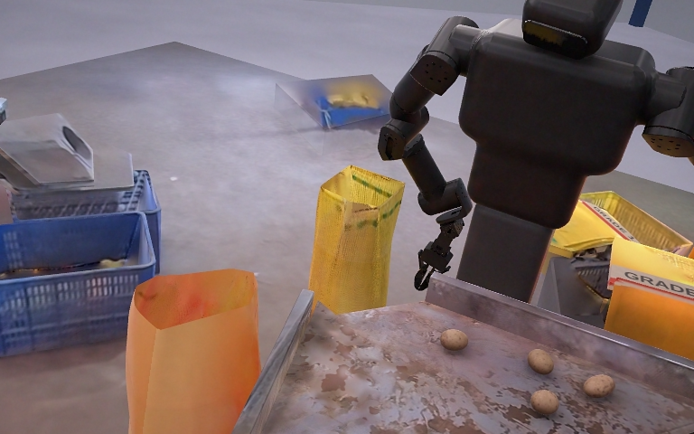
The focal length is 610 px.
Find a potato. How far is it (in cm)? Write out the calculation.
Pixel: (457, 344)
Edge pixels: (440, 339), (467, 339)
Size in pixels = 467 - 440 = 27 px
True size: about 4.8 cm
Distance from the camera = focal length * true size / size in pixels = 610 * 4.8 / 27 = 108.4 cm
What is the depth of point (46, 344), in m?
1.92
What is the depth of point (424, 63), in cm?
126.1
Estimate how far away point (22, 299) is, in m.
1.81
